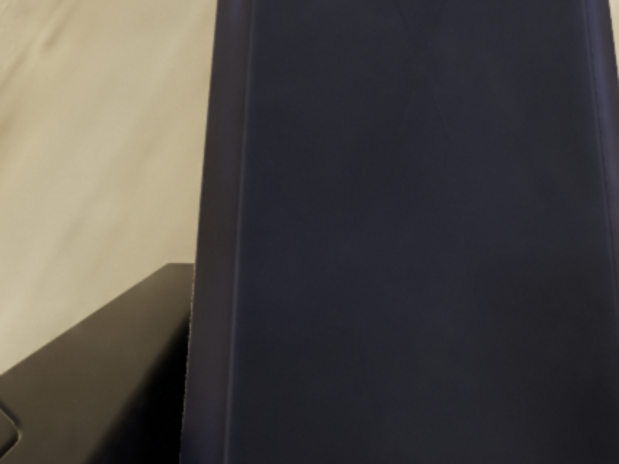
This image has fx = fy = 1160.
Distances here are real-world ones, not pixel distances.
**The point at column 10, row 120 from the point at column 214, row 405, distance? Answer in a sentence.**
From the point at column 10, row 120 to the point at column 214, row 405 it is 0.099 m.

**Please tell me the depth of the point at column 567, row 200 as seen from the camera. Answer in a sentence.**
The z-distance from the camera to the point at column 567, row 200 is 0.078 m.

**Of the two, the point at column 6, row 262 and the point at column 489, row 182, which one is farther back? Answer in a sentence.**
Between the point at column 489, row 182 and the point at column 6, row 262, the one that lies farther from the camera is the point at column 6, row 262.

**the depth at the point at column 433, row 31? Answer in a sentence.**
The distance from the camera to the point at column 433, row 31 comes out to 0.083 m.

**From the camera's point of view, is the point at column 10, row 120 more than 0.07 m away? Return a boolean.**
True

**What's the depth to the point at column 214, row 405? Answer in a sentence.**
The distance between the lens and the point at column 214, row 405 is 0.072 m.

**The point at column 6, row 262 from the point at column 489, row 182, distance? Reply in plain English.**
Straight-line distance, the point at column 6, row 262 to the point at column 489, row 182: 0.095 m.

